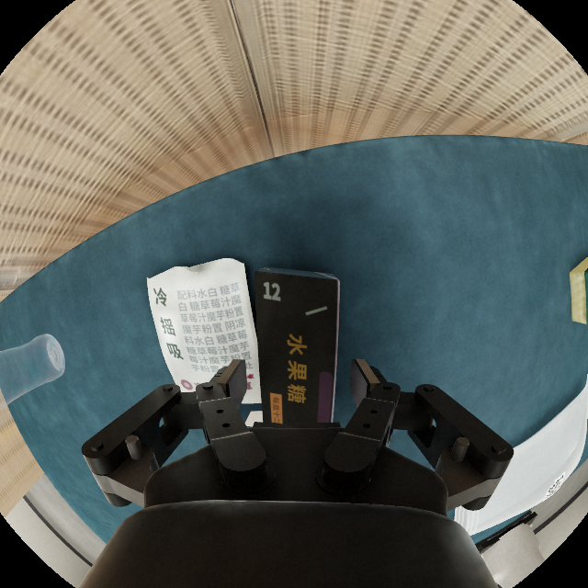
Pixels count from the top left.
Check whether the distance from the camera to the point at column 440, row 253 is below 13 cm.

Nope

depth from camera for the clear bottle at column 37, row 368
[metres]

0.158 m

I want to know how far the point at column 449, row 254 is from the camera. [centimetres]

18.0 cm

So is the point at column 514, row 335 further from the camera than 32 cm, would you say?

Nope

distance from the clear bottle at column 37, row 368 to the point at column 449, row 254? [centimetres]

41.5 cm

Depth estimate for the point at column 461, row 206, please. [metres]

0.174 m

